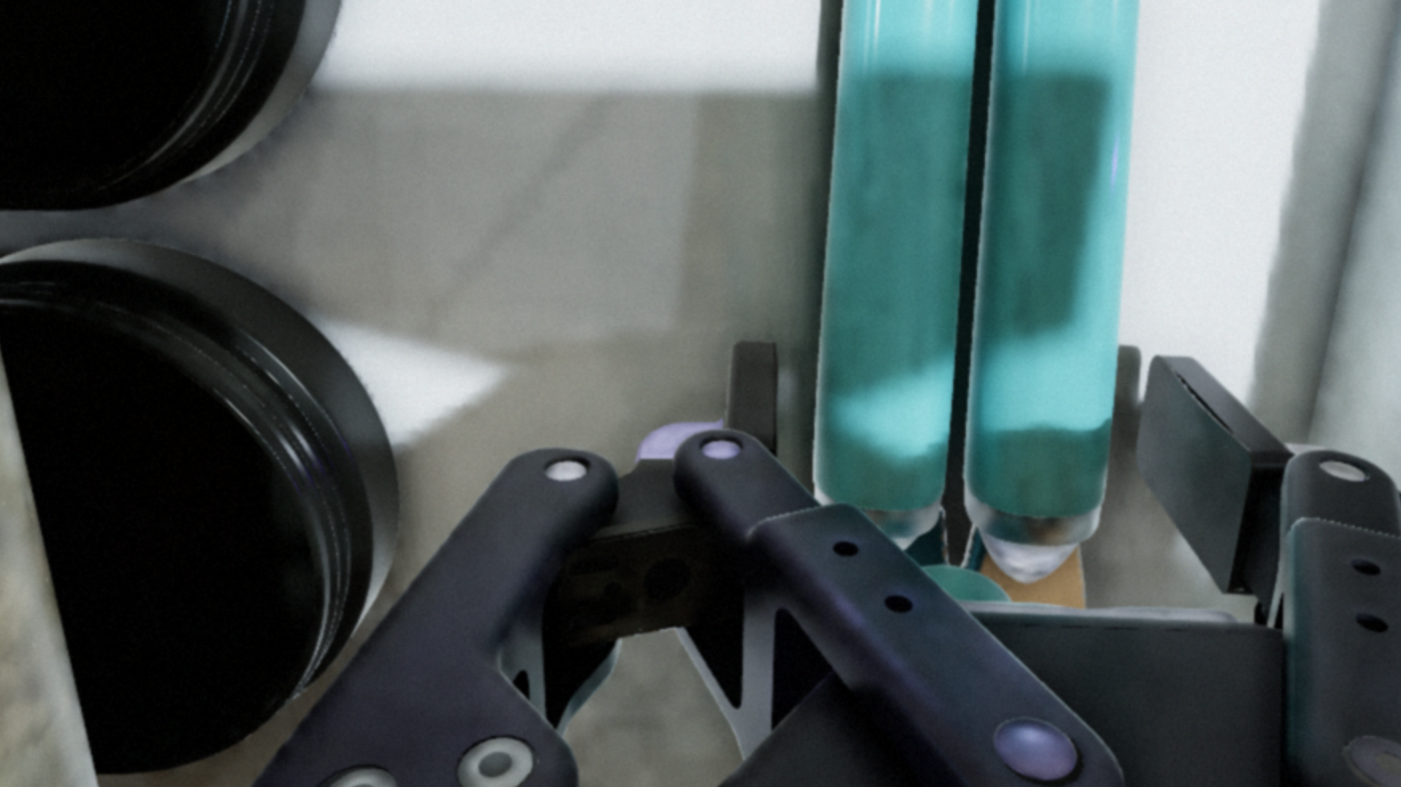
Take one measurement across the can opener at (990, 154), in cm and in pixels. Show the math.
Actual size ≈ 4.4 cm
Edge pixels: (833, 143), (1129, 164)
Size in pixels = √((1129 − 833)² + (164 − 143)²) = 297 px
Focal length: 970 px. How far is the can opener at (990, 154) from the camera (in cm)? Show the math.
Depth = focal length × actual size / size in pixels = 970 × 4.4 / 297 = 14.4 cm
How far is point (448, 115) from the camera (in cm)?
16.6
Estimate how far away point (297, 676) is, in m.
0.167
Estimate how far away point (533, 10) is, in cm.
16.1
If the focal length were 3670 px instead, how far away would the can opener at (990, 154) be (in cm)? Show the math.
Depth = focal length × actual size / size in pixels = 3670 × 4.4 / 297 = 54.4 cm
